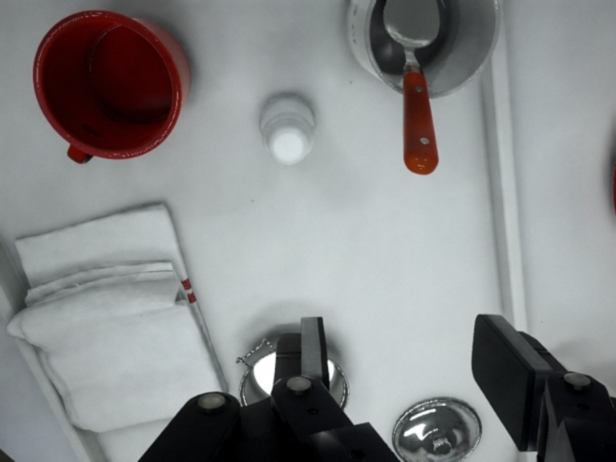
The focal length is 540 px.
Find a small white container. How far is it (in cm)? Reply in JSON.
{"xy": [281, 115], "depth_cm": 38.0}
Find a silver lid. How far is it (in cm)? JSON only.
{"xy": [449, 427], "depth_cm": 54.7}
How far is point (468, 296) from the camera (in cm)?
50.2
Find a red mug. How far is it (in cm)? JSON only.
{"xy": [77, 82], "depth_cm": 39.2}
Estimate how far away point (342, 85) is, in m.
0.423
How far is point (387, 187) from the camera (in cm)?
45.7
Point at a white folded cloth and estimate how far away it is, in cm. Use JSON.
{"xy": [99, 288], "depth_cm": 46.4}
